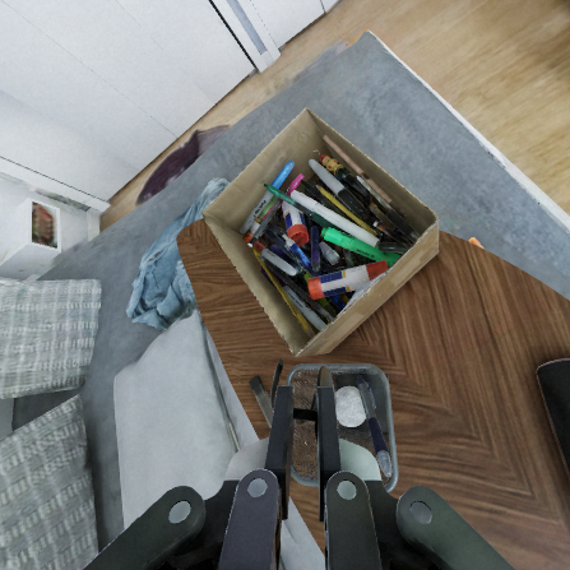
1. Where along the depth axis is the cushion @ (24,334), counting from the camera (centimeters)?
About 124.7 cm
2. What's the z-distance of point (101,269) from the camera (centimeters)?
About 147.0 cm
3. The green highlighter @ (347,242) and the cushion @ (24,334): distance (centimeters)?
About 137.1 cm
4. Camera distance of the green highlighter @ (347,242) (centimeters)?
About 36.7 cm
